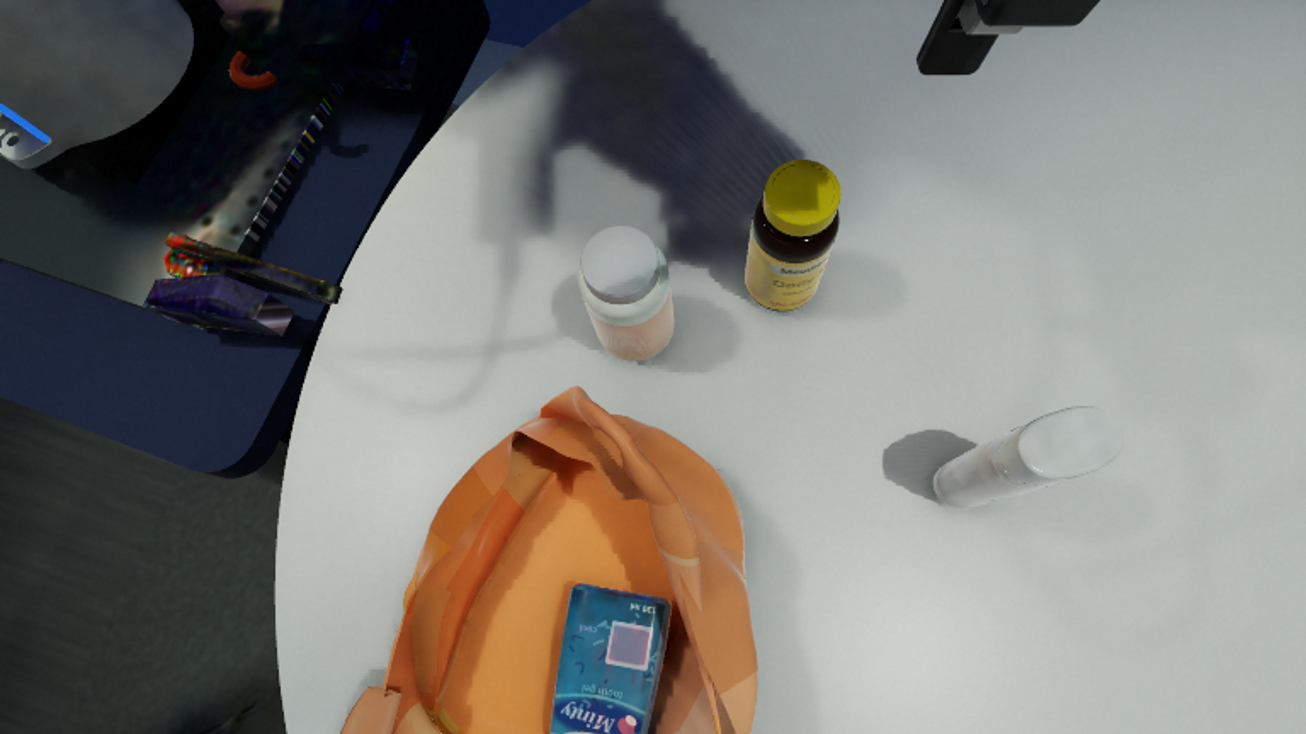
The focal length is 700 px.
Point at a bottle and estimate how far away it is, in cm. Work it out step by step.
Position in the image: (645, 316)
Edge pixels: (592, 319), (671, 296)
Size in the image = √((671 − 592)² + (319 − 296)²) = 82 px
Actual size ≈ 4.7 cm
Depth = focal length × actual size / size in the image = 700 × 4.7 / 82 = 40.1 cm
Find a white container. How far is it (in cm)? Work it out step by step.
Position in the image: (990, 476)
Edge pixels: (973, 448), (998, 499)
Size in the image = √((998 − 973)² + (499 − 448)²) = 57 px
Actual size ≈ 2.8 cm
Depth = focal length × actual size / size in the image = 700 × 2.8 / 57 = 34.4 cm
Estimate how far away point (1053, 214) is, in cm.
46.8
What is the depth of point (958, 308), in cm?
45.2
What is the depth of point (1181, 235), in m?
0.457
